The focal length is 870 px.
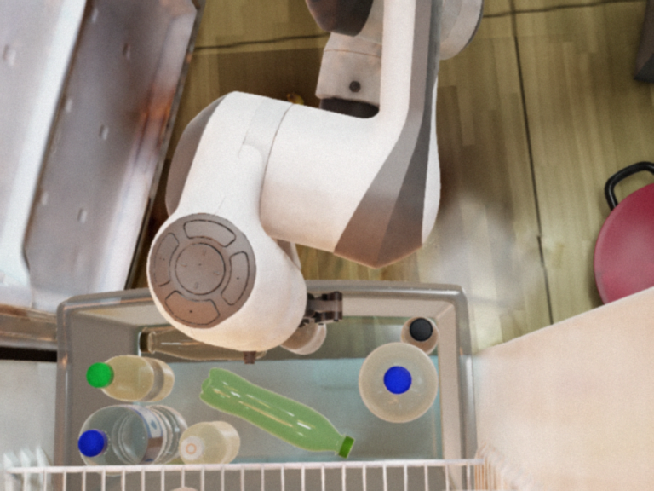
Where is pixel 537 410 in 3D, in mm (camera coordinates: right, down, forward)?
(145, 114, 599)

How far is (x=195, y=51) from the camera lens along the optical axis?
1.477 m

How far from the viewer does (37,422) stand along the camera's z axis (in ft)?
3.441

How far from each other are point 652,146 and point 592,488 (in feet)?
3.523

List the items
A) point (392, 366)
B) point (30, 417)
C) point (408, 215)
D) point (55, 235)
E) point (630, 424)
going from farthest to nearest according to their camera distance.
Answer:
point (55, 235) > point (30, 417) > point (392, 366) > point (408, 215) > point (630, 424)

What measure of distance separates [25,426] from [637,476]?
83.0cm

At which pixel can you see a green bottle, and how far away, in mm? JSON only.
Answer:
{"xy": [300, 427], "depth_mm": 1203}

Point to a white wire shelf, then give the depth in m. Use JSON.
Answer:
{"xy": [54, 468], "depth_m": 0.940}

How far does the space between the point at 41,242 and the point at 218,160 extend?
0.601m

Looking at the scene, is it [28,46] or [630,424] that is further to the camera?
[28,46]

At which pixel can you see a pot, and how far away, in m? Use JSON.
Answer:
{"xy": [611, 184], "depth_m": 1.322}

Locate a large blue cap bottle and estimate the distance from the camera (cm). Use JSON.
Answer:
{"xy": [395, 405], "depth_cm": 96.7}

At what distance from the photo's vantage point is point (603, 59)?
1.414 m

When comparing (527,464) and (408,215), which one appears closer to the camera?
(408,215)

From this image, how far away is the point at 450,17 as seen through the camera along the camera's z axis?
0.805 m

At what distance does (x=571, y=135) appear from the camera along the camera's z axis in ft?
4.593

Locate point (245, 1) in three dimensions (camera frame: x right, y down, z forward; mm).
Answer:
(-139, -417, 1483)

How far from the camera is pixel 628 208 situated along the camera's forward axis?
130.4cm

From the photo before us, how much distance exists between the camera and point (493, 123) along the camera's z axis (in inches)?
55.67

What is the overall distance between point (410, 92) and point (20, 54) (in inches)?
22.00

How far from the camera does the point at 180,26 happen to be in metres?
1.378
